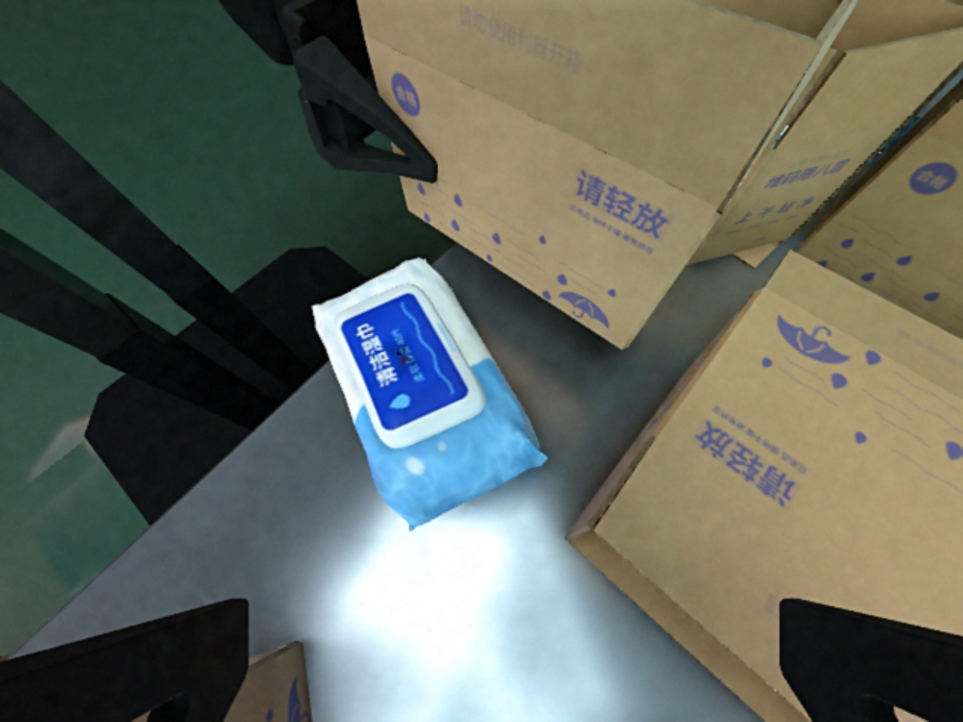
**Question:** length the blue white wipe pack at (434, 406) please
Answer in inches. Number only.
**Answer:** 5.9

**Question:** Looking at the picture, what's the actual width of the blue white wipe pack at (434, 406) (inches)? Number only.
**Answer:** 3.5

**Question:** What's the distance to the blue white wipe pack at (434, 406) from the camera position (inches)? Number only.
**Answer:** 8.2

